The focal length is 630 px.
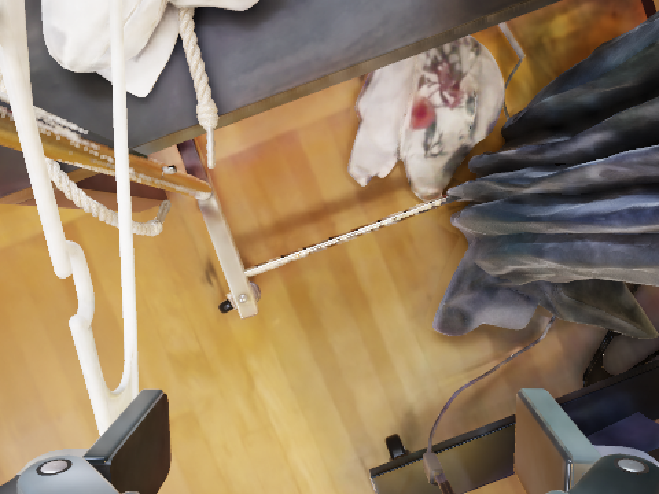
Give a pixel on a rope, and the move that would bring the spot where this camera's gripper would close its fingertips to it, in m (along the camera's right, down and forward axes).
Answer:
(102, 213), offset (-0.198, -0.071, 0.371)

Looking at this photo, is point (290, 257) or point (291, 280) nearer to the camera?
point (290, 257)

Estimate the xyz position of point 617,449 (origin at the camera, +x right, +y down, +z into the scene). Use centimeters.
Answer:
(5.8, 4.1, 12.6)

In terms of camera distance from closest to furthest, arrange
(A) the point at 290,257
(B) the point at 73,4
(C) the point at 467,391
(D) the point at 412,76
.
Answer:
(B) the point at 73,4 → (A) the point at 290,257 → (D) the point at 412,76 → (C) the point at 467,391

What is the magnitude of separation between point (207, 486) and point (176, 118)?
0.681 meters

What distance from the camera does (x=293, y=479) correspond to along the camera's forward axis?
100.0 cm

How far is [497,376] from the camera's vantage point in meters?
1.000

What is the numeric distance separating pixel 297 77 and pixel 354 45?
0.182 ft

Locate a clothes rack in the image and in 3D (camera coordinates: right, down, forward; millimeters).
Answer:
[173,179], at (-156, -68, 630)

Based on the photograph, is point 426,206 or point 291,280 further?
point 291,280

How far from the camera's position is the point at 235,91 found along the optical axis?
0.527m

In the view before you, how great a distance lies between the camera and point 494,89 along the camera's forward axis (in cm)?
91.7

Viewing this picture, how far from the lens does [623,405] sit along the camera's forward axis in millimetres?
873

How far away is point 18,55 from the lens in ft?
0.705

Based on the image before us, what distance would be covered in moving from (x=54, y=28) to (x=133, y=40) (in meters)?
0.058

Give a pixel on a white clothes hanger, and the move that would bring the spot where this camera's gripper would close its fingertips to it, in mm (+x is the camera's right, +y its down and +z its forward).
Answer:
(107, 405), offset (-107, 32, 127)

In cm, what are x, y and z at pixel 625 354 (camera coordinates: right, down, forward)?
(47.6, 17.3, 100.3)

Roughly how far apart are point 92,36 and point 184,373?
2.061 feet

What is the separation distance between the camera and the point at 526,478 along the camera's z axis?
144mm

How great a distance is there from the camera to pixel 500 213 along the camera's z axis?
2.361 ft
